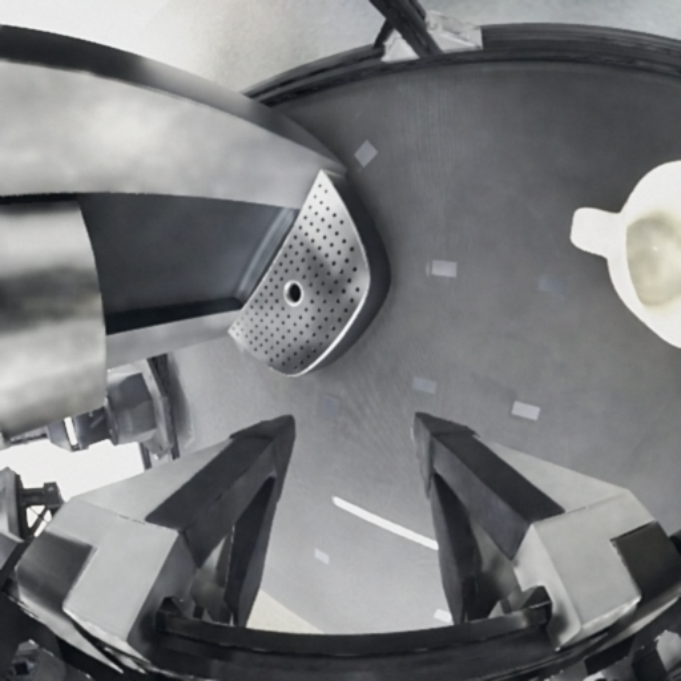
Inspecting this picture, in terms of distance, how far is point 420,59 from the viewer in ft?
0.627

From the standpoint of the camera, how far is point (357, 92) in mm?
243

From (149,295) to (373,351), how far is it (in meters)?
0.189

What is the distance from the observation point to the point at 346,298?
0.248m

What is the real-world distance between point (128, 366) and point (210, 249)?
1.249 ft

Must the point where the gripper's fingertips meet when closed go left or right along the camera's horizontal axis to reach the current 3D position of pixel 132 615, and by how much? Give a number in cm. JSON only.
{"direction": "left", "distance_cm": 3.1}

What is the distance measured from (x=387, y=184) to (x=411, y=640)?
27.1 cm

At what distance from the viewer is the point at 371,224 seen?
25.3 centimetres

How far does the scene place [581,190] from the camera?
0.167 m

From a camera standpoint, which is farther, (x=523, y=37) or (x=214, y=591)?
(x=523, y=37)

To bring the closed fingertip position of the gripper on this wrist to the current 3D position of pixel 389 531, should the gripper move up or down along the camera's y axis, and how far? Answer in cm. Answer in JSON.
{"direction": "down", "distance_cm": 16.5}

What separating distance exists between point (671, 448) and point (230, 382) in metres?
0.451

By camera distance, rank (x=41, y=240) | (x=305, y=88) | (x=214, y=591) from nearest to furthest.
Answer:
(x=214, y=591)
(x=41, y=240)
(x=305, y=88)

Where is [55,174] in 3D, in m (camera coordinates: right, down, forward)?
(-0.129, -0.075, 0.103)

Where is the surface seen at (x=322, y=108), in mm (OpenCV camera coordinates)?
(-17, -215, 266)

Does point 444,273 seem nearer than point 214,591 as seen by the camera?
No

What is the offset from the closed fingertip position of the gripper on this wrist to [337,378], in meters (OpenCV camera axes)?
(-0.008, 0.007, 0.191)

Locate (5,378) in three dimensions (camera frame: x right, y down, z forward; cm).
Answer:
(-12.3, 1.4, 8.2)

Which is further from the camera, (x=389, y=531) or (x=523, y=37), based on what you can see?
(x=389, y=531)

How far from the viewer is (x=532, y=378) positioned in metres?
0.210

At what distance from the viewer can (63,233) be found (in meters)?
0.109

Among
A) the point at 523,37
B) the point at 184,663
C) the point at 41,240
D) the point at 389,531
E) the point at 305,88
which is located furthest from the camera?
the point at 389,531

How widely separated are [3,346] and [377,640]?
0.139m

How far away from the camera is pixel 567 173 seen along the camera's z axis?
17.0 cm

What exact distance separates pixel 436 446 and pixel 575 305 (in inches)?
6.59

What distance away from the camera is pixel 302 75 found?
0.248 m

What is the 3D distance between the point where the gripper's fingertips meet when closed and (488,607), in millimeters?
76
